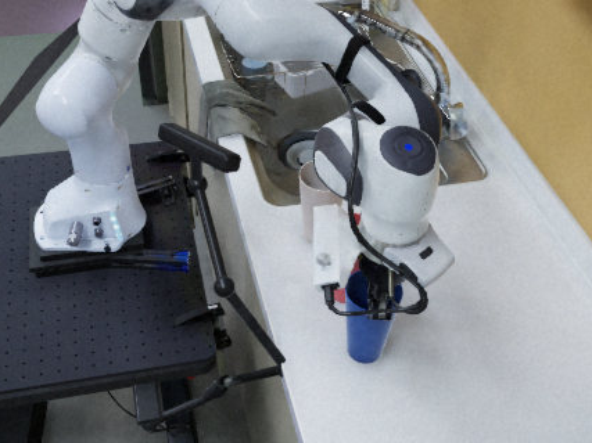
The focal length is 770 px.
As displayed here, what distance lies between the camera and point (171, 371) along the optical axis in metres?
1.408

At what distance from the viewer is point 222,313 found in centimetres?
148.4

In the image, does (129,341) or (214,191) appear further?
(214,191)

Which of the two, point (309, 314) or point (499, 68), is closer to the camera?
point (309, 314)

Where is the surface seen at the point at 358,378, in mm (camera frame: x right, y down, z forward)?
(102, 258, 1258)

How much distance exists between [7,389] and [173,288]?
1.178ft

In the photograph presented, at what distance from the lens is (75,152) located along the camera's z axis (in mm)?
1426

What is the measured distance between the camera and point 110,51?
49.49 inches

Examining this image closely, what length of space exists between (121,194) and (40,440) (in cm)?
92.7

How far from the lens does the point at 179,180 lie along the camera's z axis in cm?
178.1

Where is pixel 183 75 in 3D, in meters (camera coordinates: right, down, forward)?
(-0.352, -0.458, 2.407)

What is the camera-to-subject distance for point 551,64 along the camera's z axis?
1489 millimetres

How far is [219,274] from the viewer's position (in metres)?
1.194

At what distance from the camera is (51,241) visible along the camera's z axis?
1.541 metres

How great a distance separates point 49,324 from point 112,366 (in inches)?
6.45

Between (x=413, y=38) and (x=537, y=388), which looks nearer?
(x=537, y=388)

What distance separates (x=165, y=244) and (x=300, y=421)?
57.9cm
